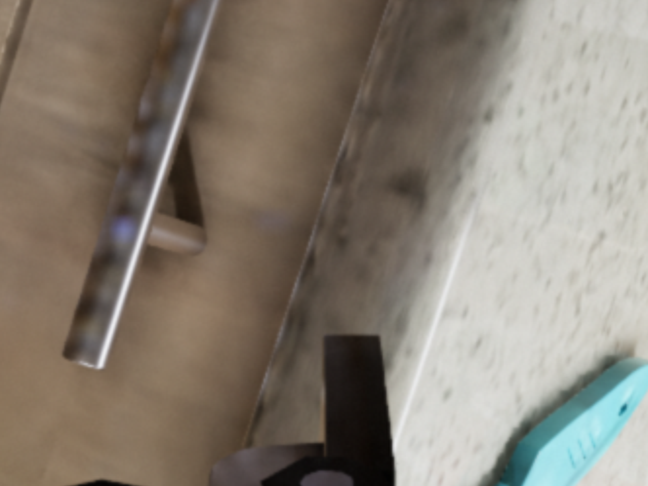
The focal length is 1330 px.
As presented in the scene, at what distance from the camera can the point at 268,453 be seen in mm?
138

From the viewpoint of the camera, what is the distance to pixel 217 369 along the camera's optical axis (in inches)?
13.67

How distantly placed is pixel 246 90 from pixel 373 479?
0.797 ft

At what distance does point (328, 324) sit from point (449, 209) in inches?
1.45

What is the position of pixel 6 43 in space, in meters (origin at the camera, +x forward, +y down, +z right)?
(0.398, -0.058, -0.093)

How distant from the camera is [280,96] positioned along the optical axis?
351 mm

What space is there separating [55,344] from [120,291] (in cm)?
5.6

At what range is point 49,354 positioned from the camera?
373mm

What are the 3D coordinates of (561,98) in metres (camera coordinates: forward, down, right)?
(0.319, -0.034, 0.057)

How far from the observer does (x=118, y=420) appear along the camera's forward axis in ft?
1.178

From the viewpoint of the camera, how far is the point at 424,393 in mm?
299

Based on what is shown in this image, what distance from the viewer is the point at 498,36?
29.0 cm

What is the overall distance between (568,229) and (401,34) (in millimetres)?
83

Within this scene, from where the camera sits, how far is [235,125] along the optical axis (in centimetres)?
35.6

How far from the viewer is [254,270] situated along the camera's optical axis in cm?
34.7

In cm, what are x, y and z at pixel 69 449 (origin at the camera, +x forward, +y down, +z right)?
(36.5, 5.7, -7.0)
